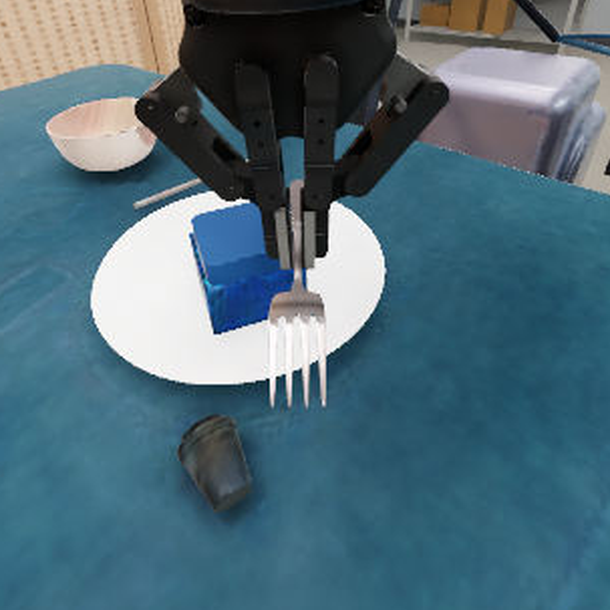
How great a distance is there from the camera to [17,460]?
0.24m

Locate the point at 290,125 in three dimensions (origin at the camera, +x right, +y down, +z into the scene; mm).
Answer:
(-7, -77, 166)

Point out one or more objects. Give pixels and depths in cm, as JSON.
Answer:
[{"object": "silver fork", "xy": [296, 307], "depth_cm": 19.0}]

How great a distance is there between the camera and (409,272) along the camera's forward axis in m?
0.34

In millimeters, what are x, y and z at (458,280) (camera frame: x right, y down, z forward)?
(107, -29, 329)

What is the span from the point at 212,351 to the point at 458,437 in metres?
0.14

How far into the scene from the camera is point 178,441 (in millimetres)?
250

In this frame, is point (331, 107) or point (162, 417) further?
point (162, 417)

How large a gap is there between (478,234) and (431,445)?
19.1 centimetres

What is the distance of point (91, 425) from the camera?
25.5 centimetres

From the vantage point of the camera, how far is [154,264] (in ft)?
1.10

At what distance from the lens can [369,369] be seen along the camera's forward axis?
0.28 meters

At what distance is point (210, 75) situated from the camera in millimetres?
149

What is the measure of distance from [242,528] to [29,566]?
0.09 m

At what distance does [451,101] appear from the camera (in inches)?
22.68

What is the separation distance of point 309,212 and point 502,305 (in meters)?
0.18

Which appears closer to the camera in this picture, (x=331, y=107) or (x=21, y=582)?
(x=331, y=107)
